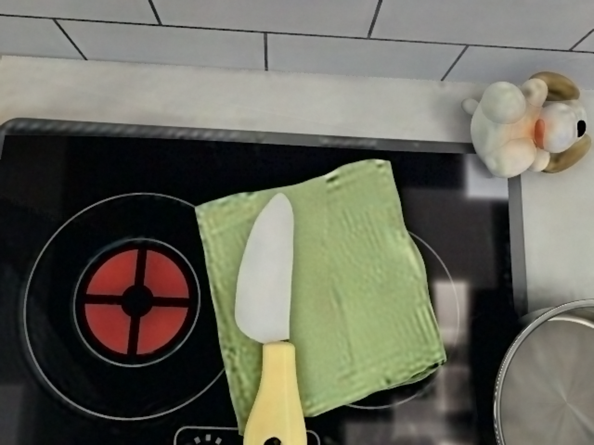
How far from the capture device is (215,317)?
0.212 meters

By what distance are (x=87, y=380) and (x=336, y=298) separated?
0.124 metres

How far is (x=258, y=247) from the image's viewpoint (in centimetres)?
20.8

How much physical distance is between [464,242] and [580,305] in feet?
0.187

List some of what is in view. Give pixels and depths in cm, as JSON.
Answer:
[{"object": "yellow-handled knife", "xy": [262, 262], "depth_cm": 20.6}]

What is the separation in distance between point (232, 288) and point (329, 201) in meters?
0.063

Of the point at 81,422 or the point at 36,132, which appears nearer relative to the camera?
the point at 81,422

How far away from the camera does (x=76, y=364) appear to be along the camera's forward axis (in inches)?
8.10

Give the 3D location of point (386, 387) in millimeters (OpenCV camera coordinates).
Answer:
(41, 76, 201)

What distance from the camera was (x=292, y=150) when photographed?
229 mm

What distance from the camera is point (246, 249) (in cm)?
20.7

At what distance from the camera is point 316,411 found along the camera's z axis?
0.654 ft

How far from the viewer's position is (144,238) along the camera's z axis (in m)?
0.217

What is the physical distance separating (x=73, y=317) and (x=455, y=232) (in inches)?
7.65

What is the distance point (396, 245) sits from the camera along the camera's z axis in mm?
213

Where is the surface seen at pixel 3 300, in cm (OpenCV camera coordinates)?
(-14.1, 3.8, 20.9)

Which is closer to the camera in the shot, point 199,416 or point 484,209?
point 199,416

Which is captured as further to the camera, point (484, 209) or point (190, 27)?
point (484, 209)
